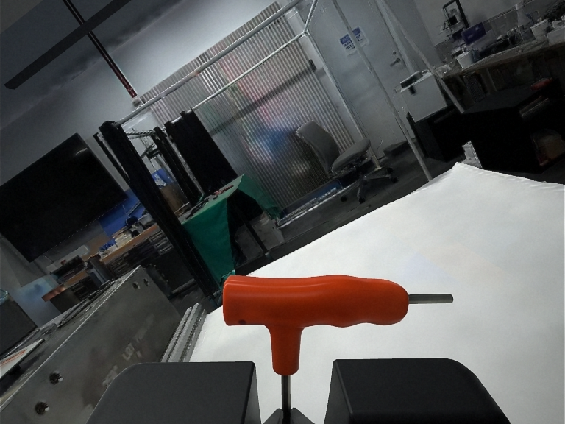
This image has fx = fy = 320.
- the written notepad located at (10,366) depth: 45.5 centimeters
- range offset the point at (447,273) behind the point at (402,306): 32.1 centimeters
- the point at (439,327) depth (from camera): 37.4 centimeters
- the point at (461,280) depth estimate: 41.7 centimeters
- nearest pick (the point at (307,421), the point at (463,260)): the point at (307,421)
- distance from camera to the point at (400,356): 37.0 centimeters
